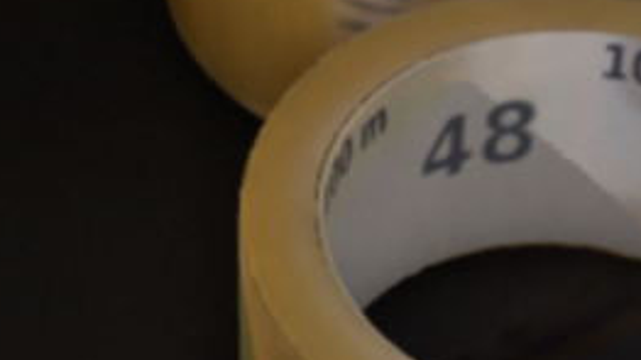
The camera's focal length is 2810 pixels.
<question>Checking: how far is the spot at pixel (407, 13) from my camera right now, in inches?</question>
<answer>17.6 in</answer>
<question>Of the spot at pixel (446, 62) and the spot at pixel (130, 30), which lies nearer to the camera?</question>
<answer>the spot at pixel (446, 62)</answer>
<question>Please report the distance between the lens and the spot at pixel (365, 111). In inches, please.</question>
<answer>17.1 in</answer>
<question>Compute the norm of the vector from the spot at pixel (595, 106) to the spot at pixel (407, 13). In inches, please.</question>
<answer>1.4 in</answer>
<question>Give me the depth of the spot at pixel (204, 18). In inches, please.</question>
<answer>19.7 in</answer>
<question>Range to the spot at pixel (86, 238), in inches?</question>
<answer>19.0 in</answer>
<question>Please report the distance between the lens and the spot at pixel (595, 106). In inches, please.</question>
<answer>18.0 in</answer>
